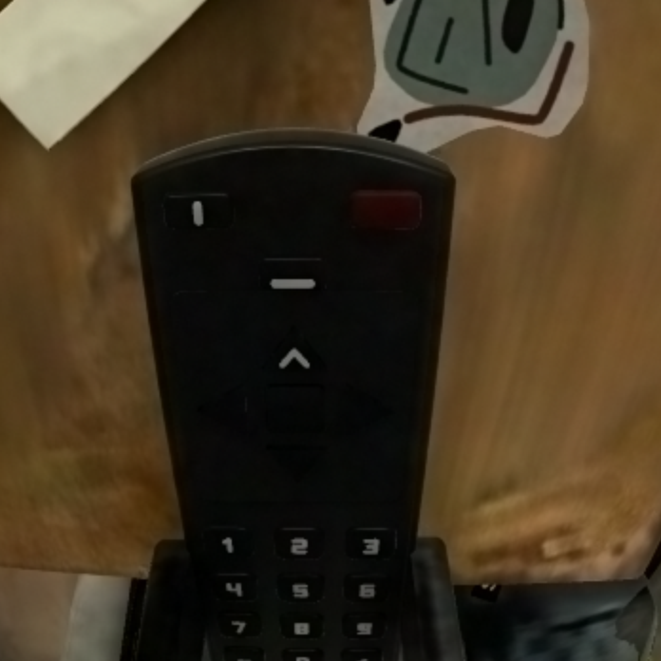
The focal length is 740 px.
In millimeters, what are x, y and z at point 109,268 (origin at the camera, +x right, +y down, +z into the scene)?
(-50, -14, 161)

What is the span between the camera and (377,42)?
0.450 feet

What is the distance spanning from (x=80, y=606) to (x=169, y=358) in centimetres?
41.7

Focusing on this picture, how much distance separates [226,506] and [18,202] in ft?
0.291

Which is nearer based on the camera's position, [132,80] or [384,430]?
[384,430]

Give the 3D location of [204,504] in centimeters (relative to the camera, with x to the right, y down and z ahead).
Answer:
(-1.9, 2.6, 10.6)

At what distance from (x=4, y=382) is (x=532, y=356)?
133mm

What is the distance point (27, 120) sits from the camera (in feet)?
0.375

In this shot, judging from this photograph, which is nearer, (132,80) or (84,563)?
(132,80)

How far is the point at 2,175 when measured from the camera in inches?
5.82

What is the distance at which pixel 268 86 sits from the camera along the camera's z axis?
0.141m

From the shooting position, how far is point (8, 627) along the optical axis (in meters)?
1.739

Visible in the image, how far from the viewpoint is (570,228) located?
15.9cm

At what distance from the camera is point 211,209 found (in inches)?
3.17

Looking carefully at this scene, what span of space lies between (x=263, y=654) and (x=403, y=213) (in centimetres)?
8.8

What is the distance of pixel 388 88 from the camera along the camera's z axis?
14.2 cm
